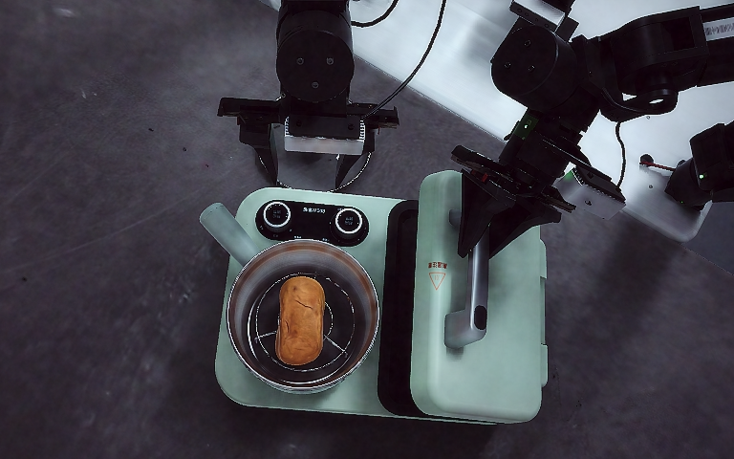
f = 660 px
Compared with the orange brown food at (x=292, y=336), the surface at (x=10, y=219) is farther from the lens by 5.9 in.
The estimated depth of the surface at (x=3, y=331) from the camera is 31.0 in.
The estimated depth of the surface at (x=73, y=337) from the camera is 31.2 in.
